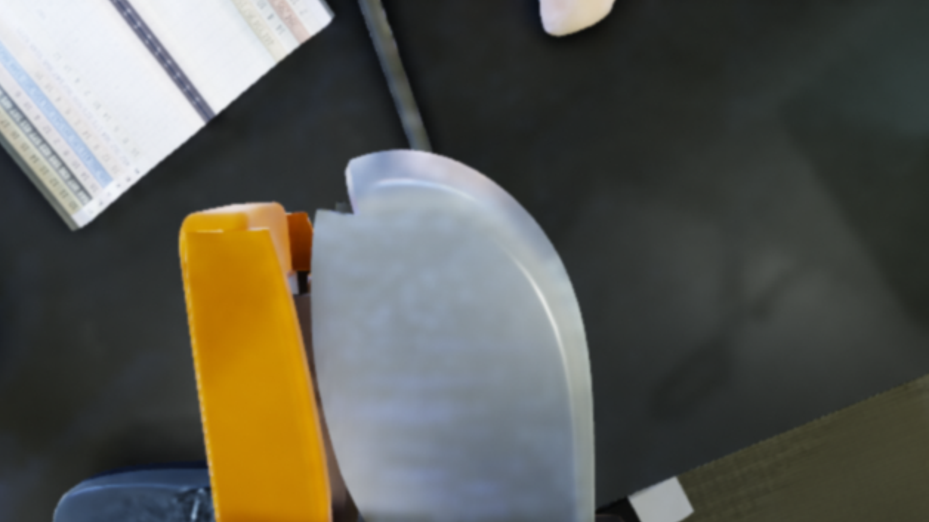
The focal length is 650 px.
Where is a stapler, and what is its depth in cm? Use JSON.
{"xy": [346, 354], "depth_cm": 8.6}
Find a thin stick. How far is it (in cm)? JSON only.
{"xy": [409, 121], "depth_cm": 27.7}
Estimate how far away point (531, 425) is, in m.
0.089
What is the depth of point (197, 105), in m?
0.283
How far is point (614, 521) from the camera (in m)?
0.112
